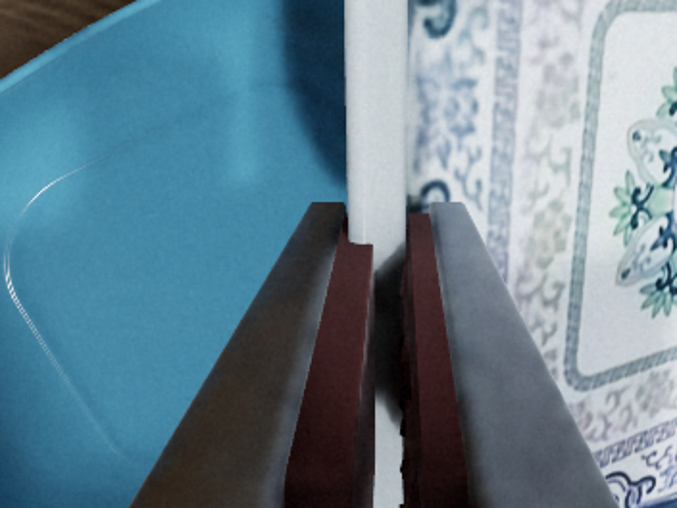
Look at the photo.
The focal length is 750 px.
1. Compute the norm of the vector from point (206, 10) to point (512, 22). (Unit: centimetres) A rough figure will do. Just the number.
8
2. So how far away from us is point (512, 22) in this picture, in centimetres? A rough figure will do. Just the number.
9
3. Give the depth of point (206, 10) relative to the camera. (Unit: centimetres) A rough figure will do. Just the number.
15
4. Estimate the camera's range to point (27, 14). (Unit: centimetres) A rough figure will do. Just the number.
15
